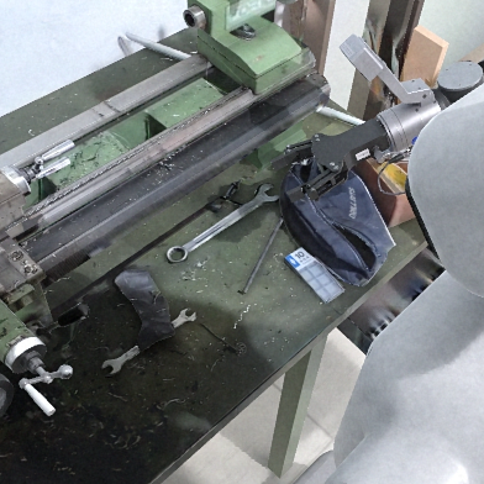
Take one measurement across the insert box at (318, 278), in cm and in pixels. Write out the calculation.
Actual span: about 9.9 cm
Endpoints: (292, 253), (337, 297)
Span in the image = sqrt((337 - 292)^2 + (297 - 253)^2) = 63 px
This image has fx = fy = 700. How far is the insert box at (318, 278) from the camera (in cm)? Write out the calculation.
Distance = focal length * actual span / span in the image = 700 * 9.9 / 63 = 110.0 cm
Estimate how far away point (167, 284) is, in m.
1.009
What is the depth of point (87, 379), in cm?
90.7
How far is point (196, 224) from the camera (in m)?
1.080
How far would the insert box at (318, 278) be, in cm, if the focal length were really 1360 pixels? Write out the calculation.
Distance = focal length * actual span / span in the image = 1360 * 9.9 / 63 = 213.7 cm
